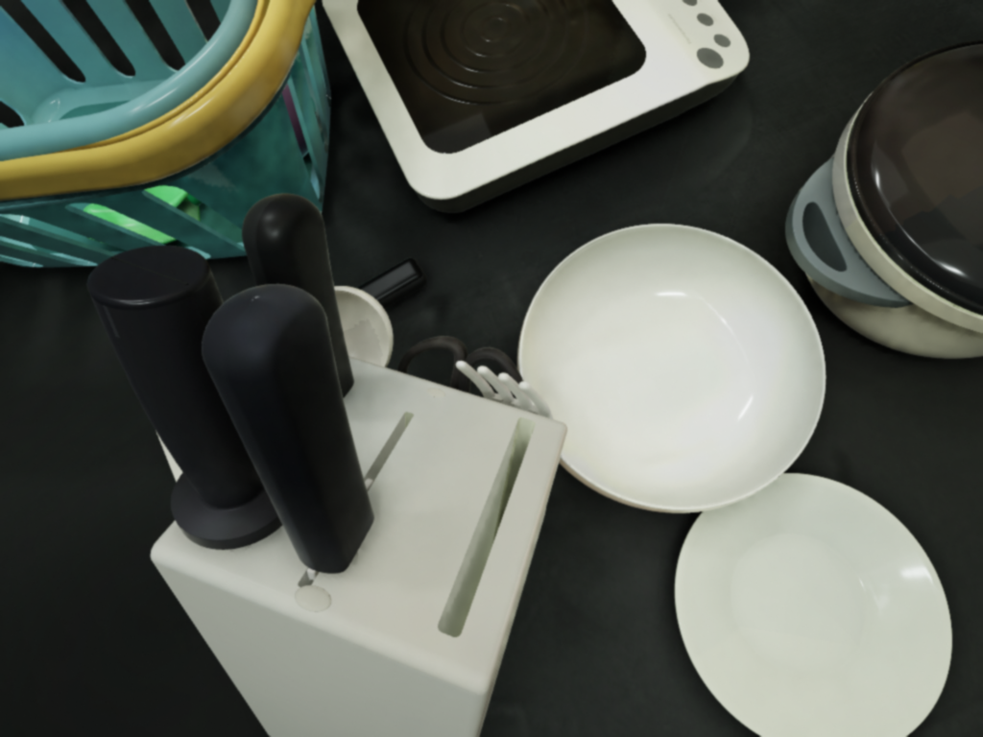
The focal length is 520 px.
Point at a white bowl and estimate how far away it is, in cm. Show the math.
Pixel: (717, 394)
Endpoints: (615, 230), (735, 502)
Span in pixels = sqrt((735 - 615)**2 + (502 - 230)**2) = 297 px
Real span ~ 12.0 cm
Depth = focal length * real span / span in pixels = 520 * 12.0 / 297 = 21.0 cm
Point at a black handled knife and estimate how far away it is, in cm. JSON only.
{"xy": [248, 336], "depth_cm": 6.1}
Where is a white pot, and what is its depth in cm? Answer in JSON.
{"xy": [817, 234], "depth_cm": 20.2}
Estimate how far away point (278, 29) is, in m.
0.142
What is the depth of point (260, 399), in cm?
6.5
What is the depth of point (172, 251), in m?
0.073
